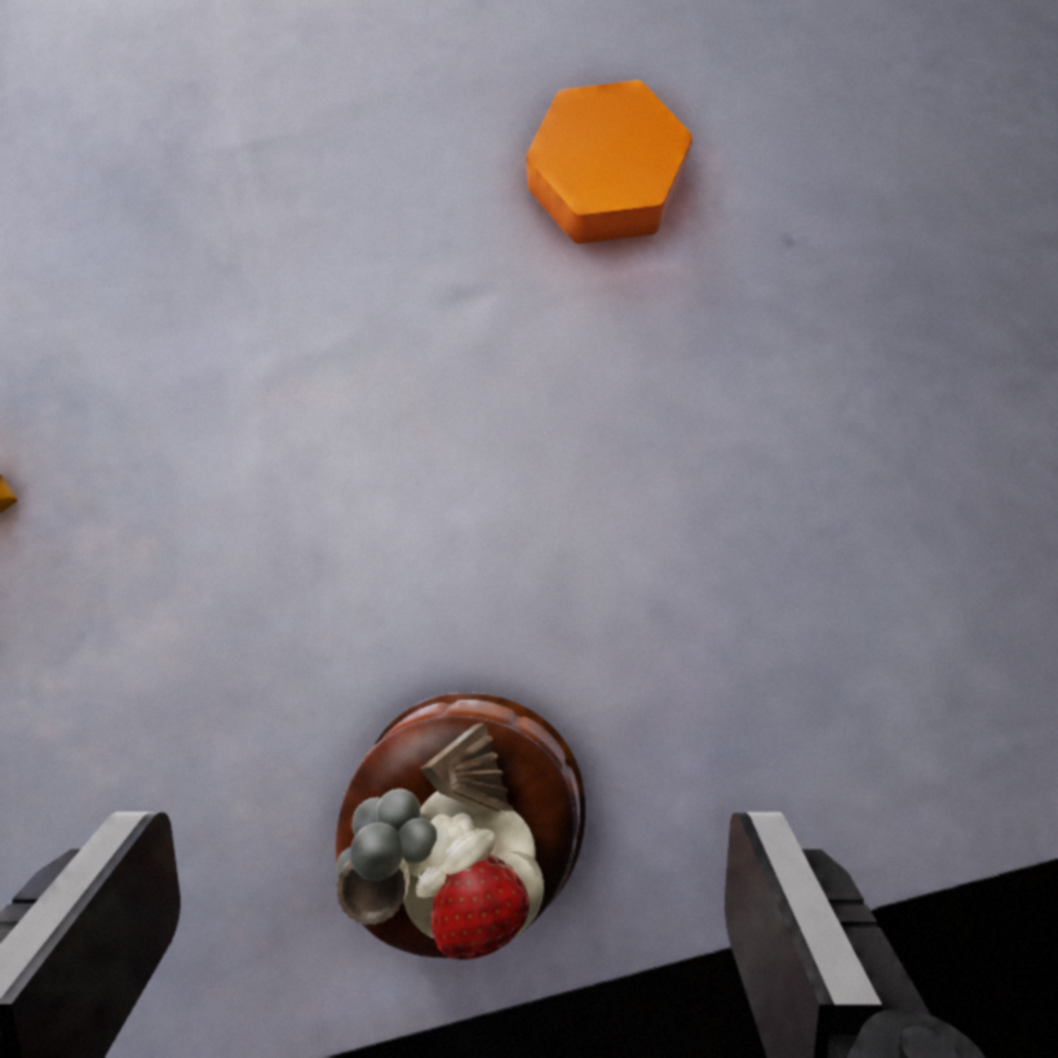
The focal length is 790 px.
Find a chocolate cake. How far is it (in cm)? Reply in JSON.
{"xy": [447, 853], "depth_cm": 15.5}
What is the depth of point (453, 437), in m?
0.244
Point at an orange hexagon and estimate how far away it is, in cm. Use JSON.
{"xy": [598, 166], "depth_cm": 24.5}
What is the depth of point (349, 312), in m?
0.255
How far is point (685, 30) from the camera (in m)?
0.275
